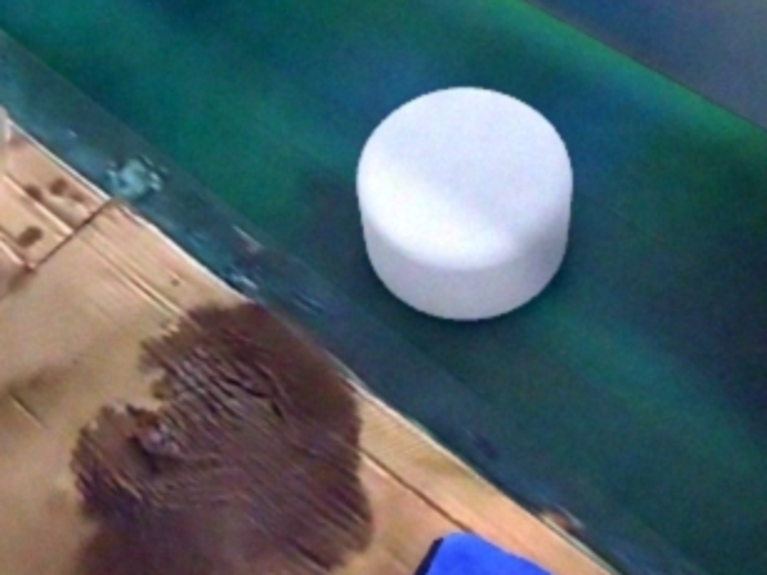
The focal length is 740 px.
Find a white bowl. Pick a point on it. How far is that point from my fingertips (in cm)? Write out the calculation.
Where the fingertips would meet: at (387, 500), depth ≈ 7.7 cm
White bowl: at (506, 192), depth ≈ 49.8 cm
Ahead = object depth - fingertip depth = 49.8 - 7.7 = 42.1 cm
Right of the fingertips ≈ 3.2 cm
Down from the fingertips ≈ -5.2 cm
Straight-line distance = √(ahead² + right² + down²) = √(42.1² + 3.2² + (-5.2)²) = 42.5 cm
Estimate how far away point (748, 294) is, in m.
0.55
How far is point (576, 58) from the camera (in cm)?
67.0
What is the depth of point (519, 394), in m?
0.52
